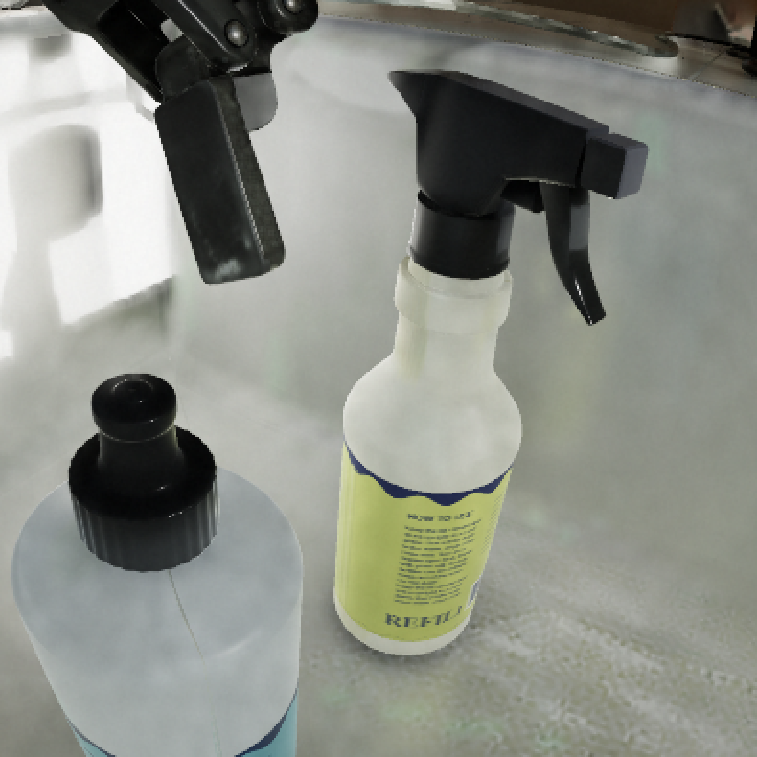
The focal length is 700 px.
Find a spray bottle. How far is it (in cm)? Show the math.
Position in the image: (426, 581)
Edges: (343, 445), (511, 472)
Size in the image = √((511 - 343)² + (472 - 445)²) = 170 px
Real size ≈ 6.3 cm
Depth = focal length · real size / size in the image = 700 · 6.3 / 170 = 25.9 cm
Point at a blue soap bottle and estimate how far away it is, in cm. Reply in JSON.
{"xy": [225, 723], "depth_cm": 11.3}
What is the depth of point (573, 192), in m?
0.18
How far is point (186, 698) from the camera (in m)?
0.10
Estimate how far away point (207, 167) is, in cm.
12.7
